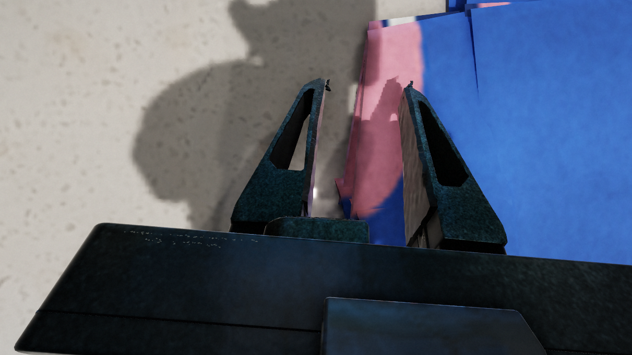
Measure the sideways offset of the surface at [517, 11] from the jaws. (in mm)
66 right

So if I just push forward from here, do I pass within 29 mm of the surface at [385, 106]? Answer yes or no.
yes

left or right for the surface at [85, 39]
left

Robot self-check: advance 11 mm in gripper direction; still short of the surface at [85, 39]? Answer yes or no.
yes

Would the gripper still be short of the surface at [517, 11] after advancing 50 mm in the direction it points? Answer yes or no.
no

